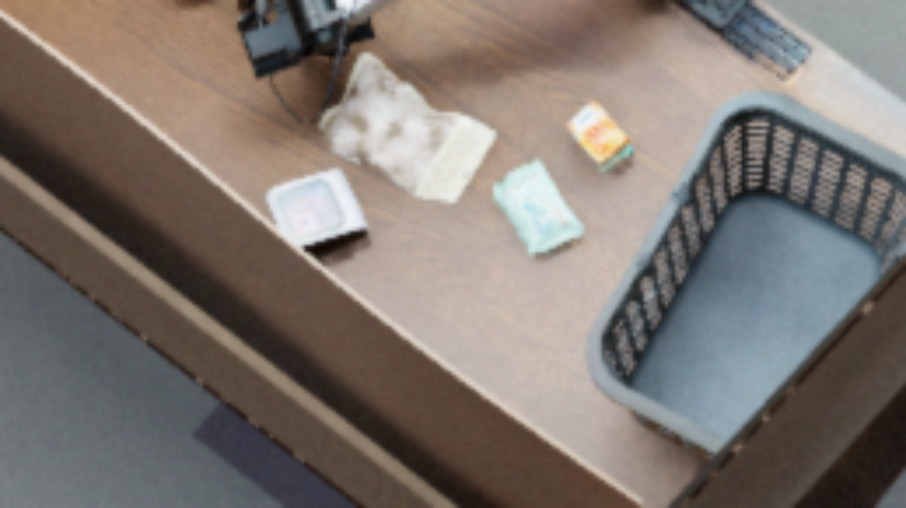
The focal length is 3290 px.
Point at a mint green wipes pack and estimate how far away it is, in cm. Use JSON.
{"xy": [536, 204], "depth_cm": 429.8}
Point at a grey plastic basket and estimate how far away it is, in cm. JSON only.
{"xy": [750, 324], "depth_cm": 425.6}
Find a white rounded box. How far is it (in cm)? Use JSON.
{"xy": [306, 215], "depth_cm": 426.6}
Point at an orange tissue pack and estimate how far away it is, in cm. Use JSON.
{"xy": [599, 134], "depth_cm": 430.3}
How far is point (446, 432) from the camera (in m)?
3.679
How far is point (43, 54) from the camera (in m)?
3.541
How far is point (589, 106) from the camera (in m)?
4.315
